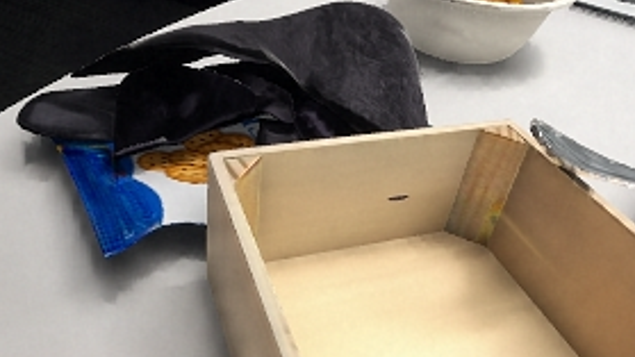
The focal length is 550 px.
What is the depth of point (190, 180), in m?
0.236
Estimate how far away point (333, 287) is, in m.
0.224
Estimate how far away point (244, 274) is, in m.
0.159
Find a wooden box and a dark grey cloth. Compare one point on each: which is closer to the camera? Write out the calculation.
Wooden box: at (479, 324), depth ≈ 21.7 cm
Dark grey cloth: at (340, 60), depth ≈ 28.2 cm
Comparison: 21.7 < 28.2
Closer to the camera: wooden box
